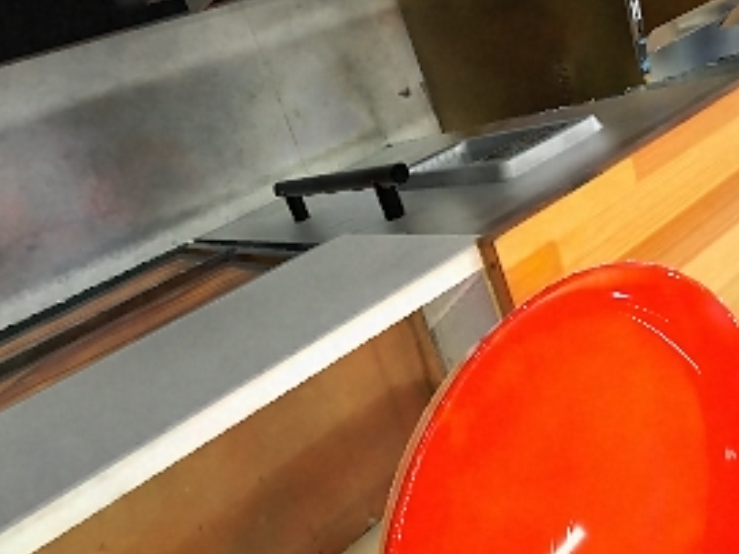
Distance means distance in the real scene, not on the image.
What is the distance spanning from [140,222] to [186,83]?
17.9 centimetres

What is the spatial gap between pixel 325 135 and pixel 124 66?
0.884 feet

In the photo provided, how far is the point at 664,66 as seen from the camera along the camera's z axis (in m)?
1.270

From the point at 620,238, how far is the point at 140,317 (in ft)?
1.197

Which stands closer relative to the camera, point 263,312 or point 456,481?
point 456,481

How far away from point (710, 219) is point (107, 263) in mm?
623

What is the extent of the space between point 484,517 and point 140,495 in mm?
175

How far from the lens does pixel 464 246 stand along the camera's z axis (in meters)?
0.296

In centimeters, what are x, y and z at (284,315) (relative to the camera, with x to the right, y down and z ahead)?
(-4.1, 1.9, 30.0)

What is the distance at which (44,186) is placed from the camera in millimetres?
691

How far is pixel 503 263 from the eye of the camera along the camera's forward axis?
28.5 cm

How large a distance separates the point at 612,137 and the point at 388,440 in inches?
10.16

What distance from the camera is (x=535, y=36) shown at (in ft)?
2.254

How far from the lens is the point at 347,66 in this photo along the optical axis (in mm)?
882

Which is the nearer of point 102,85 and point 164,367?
point 164,367

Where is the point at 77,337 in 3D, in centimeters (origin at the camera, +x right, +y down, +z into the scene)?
(-24.4, 5.1, 52.3)

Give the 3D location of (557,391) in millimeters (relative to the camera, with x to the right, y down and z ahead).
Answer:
(62, 38, 205)

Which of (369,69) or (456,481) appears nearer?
(456,481)

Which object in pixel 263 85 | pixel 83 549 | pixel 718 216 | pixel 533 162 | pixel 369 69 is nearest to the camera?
pixel 83 549

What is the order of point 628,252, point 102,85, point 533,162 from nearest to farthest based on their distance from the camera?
point 628,252 < point 533,162 < point 102,85

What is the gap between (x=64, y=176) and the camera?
27.56 inches

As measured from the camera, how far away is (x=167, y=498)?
298 mm

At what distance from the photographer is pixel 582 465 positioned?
0.686 ft
